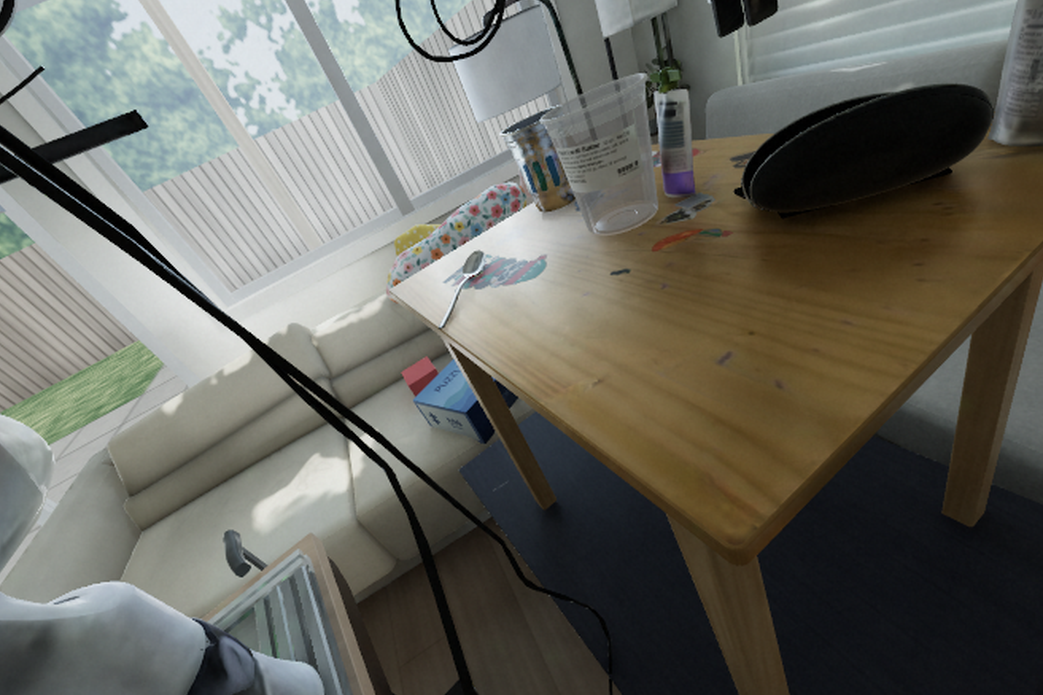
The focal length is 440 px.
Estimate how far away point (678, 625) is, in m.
0.664
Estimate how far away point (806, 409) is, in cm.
24.0
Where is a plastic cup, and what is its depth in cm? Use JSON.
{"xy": [601, 116], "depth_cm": 43.3}
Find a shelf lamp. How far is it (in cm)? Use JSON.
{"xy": [636, 3], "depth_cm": 168.4}
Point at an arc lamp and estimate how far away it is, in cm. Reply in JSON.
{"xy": [498, 67], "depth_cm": 156.8}
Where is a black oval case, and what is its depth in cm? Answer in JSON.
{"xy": [859, 134], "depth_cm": 32.6}
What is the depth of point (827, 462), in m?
0.214
